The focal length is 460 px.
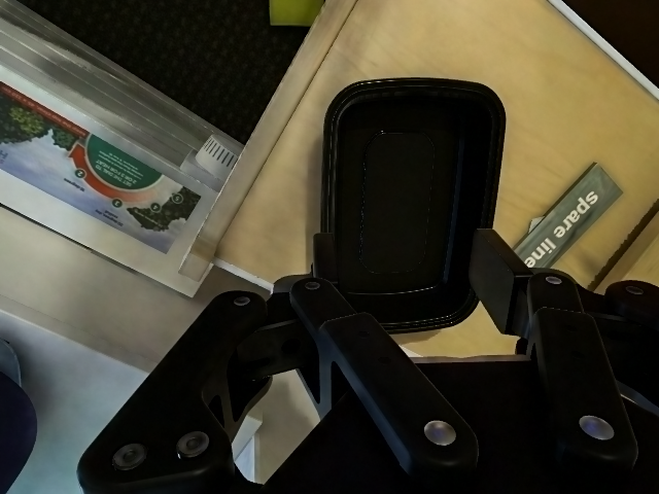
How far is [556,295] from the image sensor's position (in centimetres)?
11.5

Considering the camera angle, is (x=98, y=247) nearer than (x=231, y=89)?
Yes

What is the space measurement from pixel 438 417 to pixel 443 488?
0.033ft

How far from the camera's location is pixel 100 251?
1.610 ft

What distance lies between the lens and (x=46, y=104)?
0.434 metres

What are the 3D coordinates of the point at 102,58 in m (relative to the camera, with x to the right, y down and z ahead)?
(-0.386, -0.321, 0.782)

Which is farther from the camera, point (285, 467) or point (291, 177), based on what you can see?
point (291, 177)

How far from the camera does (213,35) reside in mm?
981

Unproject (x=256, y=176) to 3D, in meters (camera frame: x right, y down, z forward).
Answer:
(-0.063, -0.061, 0.399)

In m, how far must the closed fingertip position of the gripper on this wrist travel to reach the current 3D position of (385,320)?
0.270

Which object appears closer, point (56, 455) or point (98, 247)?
point (56, 455)

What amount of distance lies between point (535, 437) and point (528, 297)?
0.049 metres

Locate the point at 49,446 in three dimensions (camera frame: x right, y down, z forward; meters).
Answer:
(-0.225, 0.160, 0.370)

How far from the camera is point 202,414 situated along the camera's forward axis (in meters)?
0.081

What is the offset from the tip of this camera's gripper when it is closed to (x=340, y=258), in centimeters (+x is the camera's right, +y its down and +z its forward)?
(-1.6, 1.0, 26.8)

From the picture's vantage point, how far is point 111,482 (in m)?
0.069

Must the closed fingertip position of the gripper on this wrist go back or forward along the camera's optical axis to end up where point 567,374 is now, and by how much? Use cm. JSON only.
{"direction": "back", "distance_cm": 8.8}

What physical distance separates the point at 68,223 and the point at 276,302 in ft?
1.429

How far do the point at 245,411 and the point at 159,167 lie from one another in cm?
40.7

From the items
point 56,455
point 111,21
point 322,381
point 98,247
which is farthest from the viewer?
point 111,21

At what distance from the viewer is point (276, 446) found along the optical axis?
0.404 metres

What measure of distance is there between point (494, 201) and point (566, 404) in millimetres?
342

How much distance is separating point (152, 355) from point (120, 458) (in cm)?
36.3

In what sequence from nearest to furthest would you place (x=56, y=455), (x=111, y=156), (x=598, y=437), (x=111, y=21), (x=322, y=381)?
(x=598, y=437)
(x=322, y=381)
(x=56, y=455)
(x=111, y=156)
(x=111, y=21)

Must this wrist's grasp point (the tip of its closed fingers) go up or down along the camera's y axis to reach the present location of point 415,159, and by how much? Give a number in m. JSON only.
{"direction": "up", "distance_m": 0.080}

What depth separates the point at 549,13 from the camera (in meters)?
0.392

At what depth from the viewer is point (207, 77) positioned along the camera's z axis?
3.307ft
